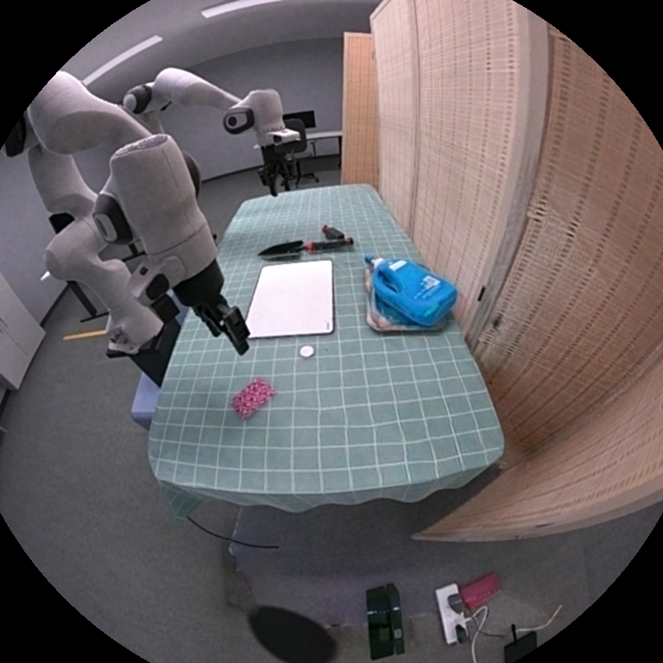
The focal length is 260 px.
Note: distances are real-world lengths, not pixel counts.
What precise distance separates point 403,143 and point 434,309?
66.3 cm

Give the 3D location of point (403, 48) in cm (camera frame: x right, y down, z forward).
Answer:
(22.8, -89.5, 44.6)

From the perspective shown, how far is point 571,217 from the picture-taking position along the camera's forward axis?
0.27 m

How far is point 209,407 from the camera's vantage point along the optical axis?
485mm

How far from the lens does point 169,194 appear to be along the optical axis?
207 millimetres

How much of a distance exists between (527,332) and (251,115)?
2.899 ft

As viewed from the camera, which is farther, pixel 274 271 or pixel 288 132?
pixel 274 271

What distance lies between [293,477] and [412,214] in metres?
0.87

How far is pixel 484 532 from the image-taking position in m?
0.35

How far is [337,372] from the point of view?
1.705ft

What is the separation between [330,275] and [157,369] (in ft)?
1.98

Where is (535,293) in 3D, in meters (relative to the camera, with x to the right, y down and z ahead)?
(0.400, -0.073, 0.397)

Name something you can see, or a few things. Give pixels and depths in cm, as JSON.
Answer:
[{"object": "socket strip", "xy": [444, 597], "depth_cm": 57.1}, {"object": "whiteboard", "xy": [284, 293], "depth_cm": 69.0}, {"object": "black box", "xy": [384, 602], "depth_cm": 54.2}, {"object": "red box", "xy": [475, 588], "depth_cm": 56.9}, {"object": "blue detergent bottle", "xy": [436, 296], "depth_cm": 53.2}, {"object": "black garden trowel", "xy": [294, 249], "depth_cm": 81.7}]

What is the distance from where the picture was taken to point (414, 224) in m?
0.83

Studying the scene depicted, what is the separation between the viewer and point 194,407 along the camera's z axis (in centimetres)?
48.6

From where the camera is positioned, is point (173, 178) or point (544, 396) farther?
point (544, 396)

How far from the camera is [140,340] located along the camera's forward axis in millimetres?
584

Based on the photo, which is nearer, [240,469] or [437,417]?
[240,469]
